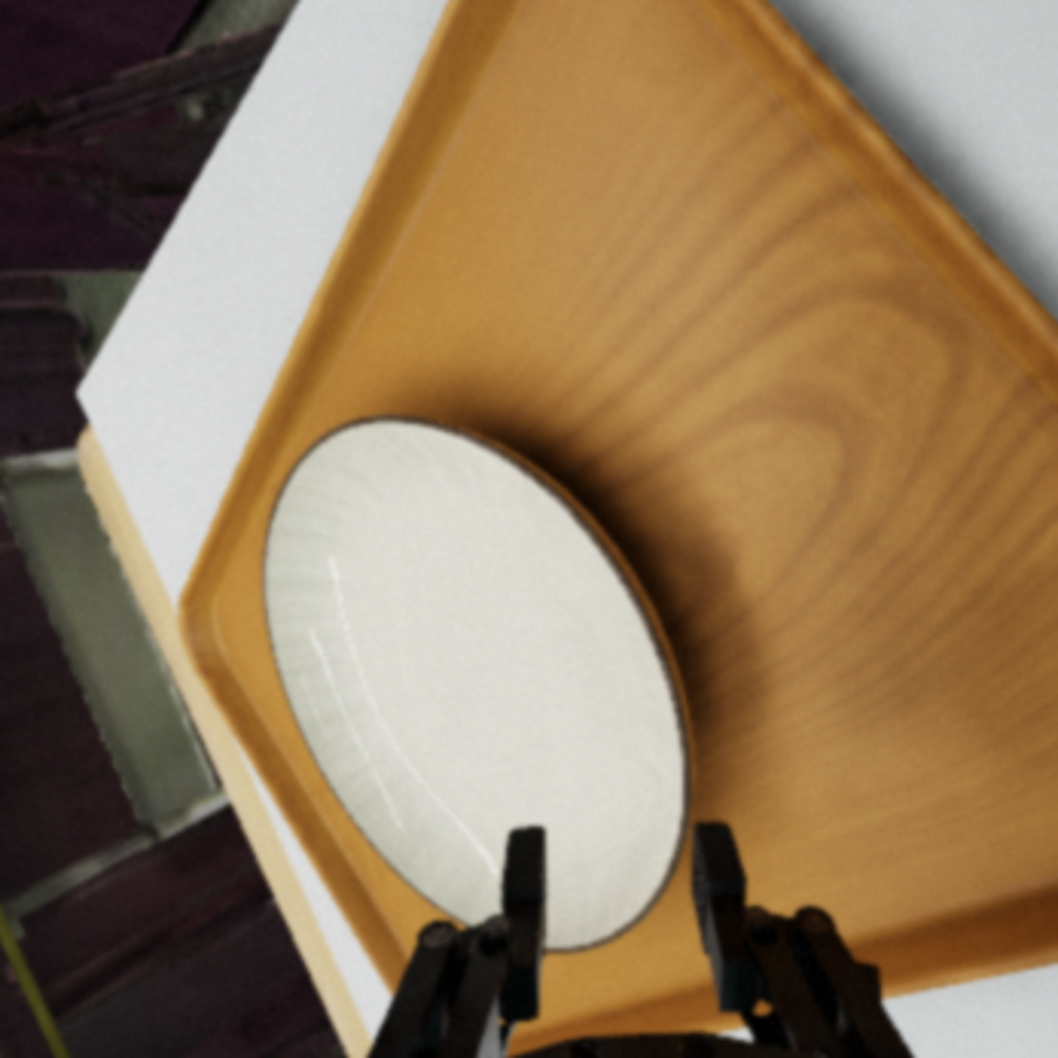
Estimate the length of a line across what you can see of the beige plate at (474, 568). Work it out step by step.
Actual span ≈ 18.0 cm
Edge pixels: (351, 421), (611, 941)
Span in the image = √((611 − 351)² + (941 − 421)²) = 581 px
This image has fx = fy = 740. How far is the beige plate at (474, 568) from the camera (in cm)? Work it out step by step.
Depth = focal length × actual span ÷ span in the image = 740 × 18.0 ÷ 581 = 22.9 cm
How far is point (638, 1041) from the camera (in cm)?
10.8
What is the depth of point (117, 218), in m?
1.150
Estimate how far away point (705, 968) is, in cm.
23.9
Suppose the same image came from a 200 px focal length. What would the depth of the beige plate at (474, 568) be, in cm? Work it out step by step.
Depth = focal length × actual span ÷ span in the image = 200 × 18.0 ÷ 581 = 6.2 cm
